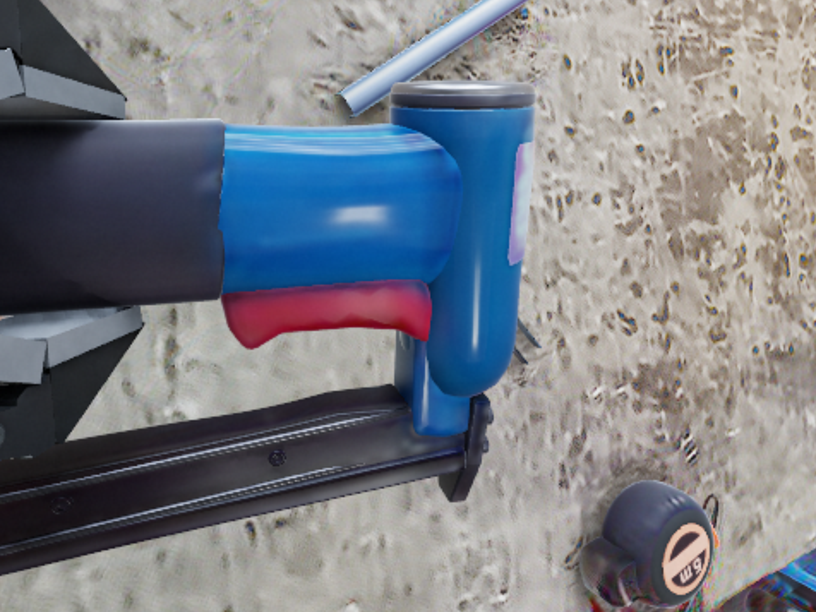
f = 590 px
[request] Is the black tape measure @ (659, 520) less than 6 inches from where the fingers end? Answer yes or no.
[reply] No.
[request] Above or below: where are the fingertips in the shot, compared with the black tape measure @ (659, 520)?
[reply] Above.
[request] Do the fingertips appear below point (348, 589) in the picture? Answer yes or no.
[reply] No.
